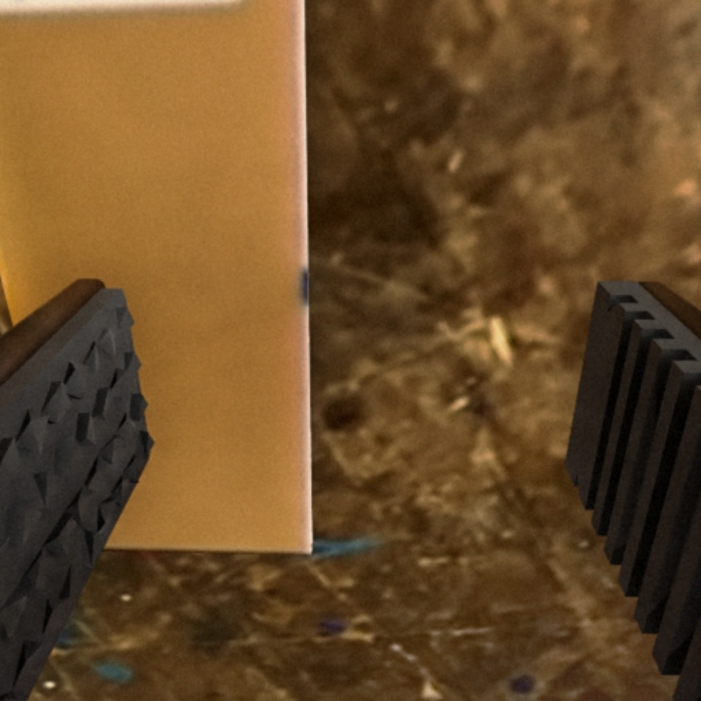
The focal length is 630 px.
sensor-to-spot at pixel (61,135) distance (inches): 3.4
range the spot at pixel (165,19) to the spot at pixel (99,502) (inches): 2.4
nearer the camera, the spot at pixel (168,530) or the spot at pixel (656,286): spot at pixel (656,286)
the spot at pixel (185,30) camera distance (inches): 3.2
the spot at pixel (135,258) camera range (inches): 3.7
